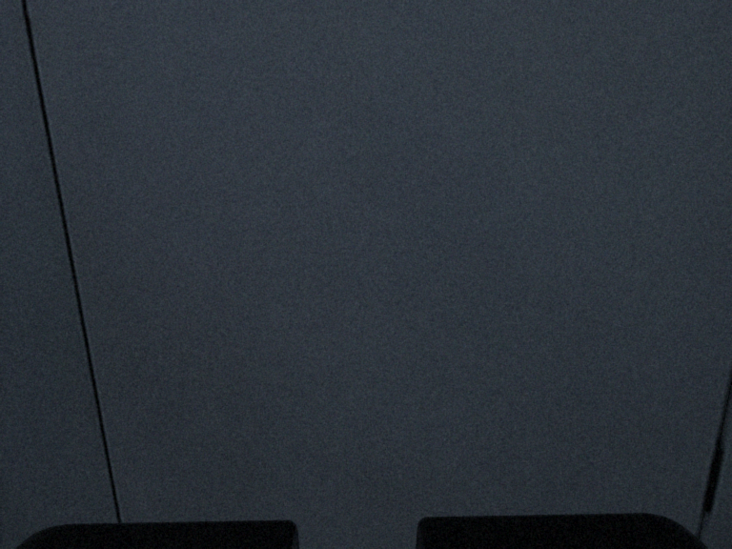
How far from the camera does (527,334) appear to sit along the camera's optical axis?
1.251 feet

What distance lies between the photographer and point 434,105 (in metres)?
0.35

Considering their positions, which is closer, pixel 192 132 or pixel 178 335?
pixel 192 132

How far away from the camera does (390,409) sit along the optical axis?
41.8 cm

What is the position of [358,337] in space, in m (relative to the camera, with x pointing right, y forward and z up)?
(-0.004, 0.405, -0.038)

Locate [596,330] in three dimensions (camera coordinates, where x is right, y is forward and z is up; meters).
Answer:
(0.128, 0.372, -0.031)

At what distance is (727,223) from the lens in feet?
1.10

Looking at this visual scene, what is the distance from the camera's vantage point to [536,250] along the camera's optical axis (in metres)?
0.36

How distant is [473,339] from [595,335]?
6.7cm

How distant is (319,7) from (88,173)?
175 mm

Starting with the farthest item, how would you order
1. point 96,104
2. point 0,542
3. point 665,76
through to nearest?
point 0,542 → point 96,104 → point 665,76

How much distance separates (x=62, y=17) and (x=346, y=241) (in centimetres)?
20.1

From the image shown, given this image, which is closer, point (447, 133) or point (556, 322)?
point (447, 133)

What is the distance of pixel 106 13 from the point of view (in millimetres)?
367

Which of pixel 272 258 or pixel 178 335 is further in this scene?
pixel 178 335

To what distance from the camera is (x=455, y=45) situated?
0.33 metres

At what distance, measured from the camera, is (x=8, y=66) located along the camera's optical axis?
0.39 metres

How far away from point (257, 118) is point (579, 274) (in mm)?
196

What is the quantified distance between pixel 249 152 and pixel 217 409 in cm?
17.8

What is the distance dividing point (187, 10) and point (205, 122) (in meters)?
0.06

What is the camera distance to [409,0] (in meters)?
0.33

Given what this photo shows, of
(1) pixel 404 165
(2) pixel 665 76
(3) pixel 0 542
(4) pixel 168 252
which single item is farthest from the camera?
(3) pixel 0 542

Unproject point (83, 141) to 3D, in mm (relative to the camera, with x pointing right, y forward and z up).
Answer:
(-168, 398, 79)
